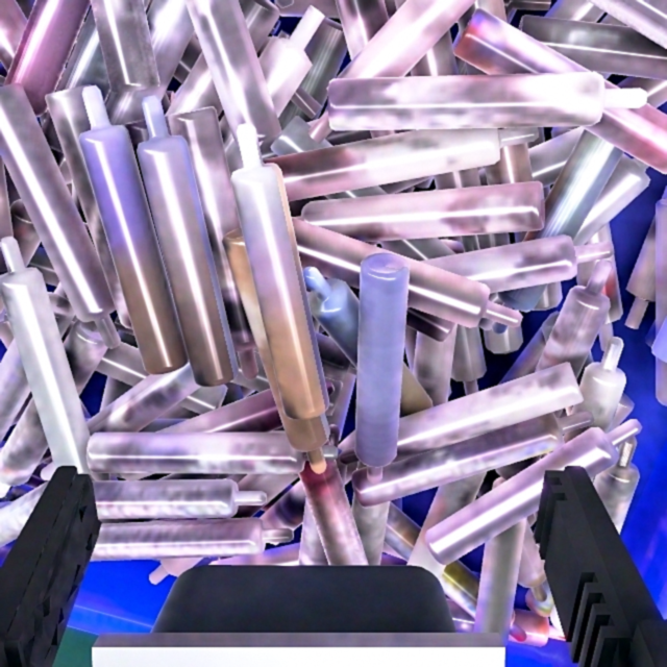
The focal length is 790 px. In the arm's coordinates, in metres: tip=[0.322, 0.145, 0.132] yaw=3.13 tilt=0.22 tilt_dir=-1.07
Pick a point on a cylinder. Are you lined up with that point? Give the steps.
Cylinder: at (413, 427)
Going straight down, the gripper lands at: (354, 362)
Offset right in the image: about 0.016 m
Offset up in the image: about -0.012 m
Image right, in the arm's axes = (cos(yaw), sin(yaw)) = (cos(3.13), sin(3.13)) = (-1.000, 0.012)
Image up, in the arm's axes = (-sin(yaw), cos(yaw)) = (-0.012, -1.000)
Move = offset right * image right + offset up * image up = 0.016 * (-1.000, 0.012) + (-0.012) * (-0.012, -1.000) = (-0.016, 0.012) m
New position = tip + move = (0.322, 0.145) + (-0.016, 0.012) = (0.306, 0.157) m
Length of the move = sqrt((-0.016)^2 + 0.012^2) = 0.02000 m
Lined up (within 0.02 m)? 0.02000 >= 0.02, so no
